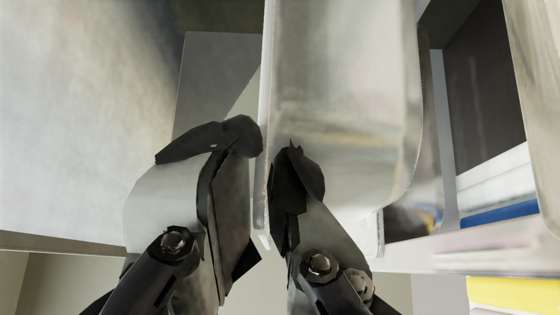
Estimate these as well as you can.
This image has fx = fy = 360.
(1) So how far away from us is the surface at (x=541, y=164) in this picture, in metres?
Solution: 0.105
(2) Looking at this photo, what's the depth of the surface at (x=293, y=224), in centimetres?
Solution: 9.9
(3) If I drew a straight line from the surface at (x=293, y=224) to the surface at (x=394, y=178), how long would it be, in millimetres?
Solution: 62
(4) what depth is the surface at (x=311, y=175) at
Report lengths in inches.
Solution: 4.2
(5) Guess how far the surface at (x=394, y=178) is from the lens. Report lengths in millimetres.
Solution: 144
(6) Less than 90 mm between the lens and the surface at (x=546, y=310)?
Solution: nope
